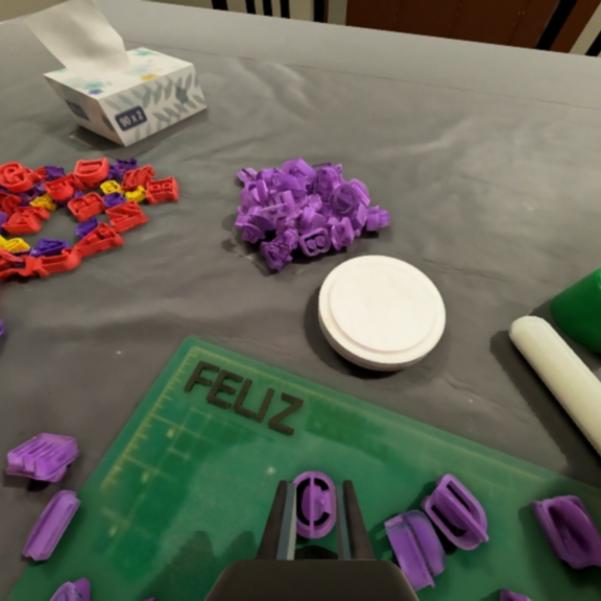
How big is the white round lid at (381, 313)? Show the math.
Real span ≈ 9.9 cm
Edges: (318, 313), (445, 313)
Span in the image = 445 - 318 = 127 px
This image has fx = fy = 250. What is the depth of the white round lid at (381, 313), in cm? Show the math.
Depth = focal length × real span / span in the image = 250 × 9.9 / 127 = 19.5 cm
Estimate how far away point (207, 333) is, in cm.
20.6
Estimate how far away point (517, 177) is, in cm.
32.2
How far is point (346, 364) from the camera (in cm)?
19.4
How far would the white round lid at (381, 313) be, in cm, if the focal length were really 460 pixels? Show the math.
Depth = focal length × real span / span in the image = 460 × 9.9 / 127 = 35.9 cm
